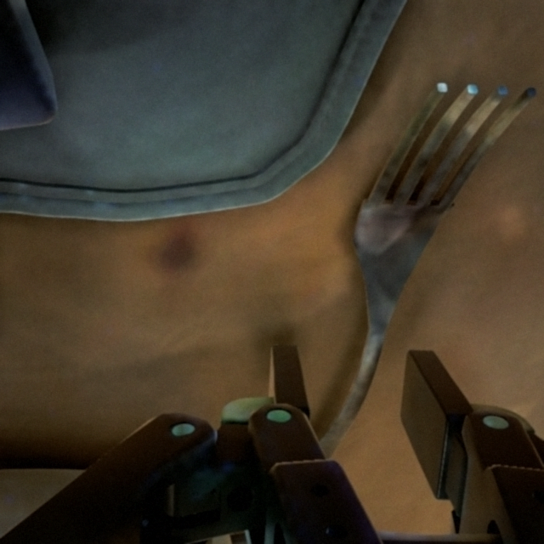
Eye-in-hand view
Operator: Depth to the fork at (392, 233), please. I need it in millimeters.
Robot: About 148 mm.
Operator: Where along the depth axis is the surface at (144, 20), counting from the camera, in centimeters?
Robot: Roughly 9.5 cm.
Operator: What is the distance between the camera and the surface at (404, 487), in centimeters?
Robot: About 24.9 cm.
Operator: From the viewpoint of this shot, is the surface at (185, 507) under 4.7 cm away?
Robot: no
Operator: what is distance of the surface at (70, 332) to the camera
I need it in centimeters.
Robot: 15.0 cm.
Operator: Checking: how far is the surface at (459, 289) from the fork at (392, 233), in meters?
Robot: 0.038 m
